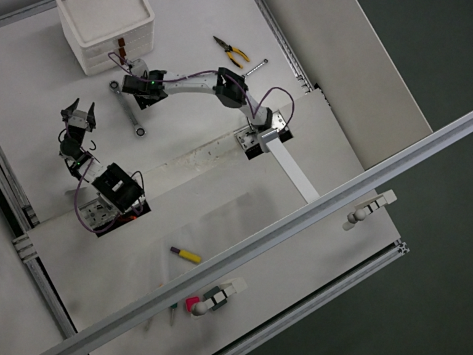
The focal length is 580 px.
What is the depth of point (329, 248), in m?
2.24
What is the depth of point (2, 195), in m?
2.14
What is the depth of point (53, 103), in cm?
210.4
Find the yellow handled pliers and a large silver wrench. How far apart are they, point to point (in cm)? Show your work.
Yellow handled pliers: at (226, 50), depth ≈ 229.1 cm
Large silver wrench: at (129, 112), depth ≈ 215.4 cm
Offset across the image ≈ 43.4 cm
Depth offset = 229.1 - 215.4 = 13.7 cm
Distance = √(offset across the image² + depth offset²) = √(43.4² + 13.7²) = 45.5 cm
